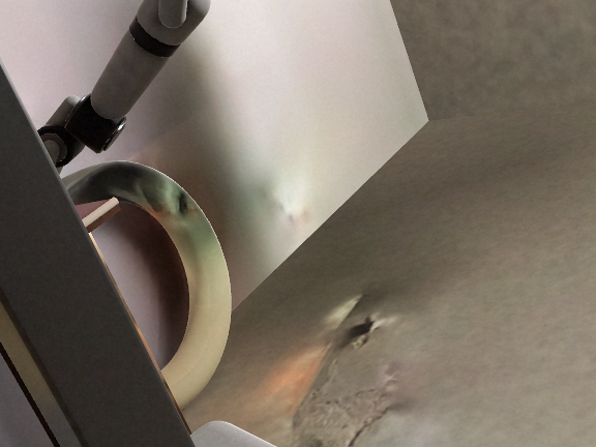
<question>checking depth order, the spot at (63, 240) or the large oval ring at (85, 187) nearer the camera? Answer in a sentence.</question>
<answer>In the depth comparison of the spot at (63, 240) and the large oval ring at (85, 187), the closer one is the spot at (63, 240).</answer>
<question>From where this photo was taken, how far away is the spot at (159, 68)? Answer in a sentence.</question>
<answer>The spot at (159, 68) is at a depth of 46.8 in.</answer>
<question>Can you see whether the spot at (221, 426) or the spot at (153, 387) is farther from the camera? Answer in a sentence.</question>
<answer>Between the spot at (153, 387) and the spot at (221, 426), the one that lies farther from the camera is the spot at (221, 426).</answer>
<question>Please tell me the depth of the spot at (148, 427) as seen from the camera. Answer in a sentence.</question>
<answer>The spot at (148, 427) appears at a camera distance of 38.0 in.</answer>
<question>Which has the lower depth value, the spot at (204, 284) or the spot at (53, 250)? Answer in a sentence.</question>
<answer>Looking at the spot at (204, 284) and the spot at (53, 250), the camera sits closer to the spot at (53, 250).</answer>
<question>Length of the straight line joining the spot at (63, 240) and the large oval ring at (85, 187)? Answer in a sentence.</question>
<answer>The direct distance between the spot at (63, 240) and the large oval ring at (85, 187) works out to 35.8 in.</answer>
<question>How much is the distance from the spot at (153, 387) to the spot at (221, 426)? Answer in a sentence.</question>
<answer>The straight-line distance between the spot at (153, 387) and the spot at (221, 426) is 18.8 in.</answer>
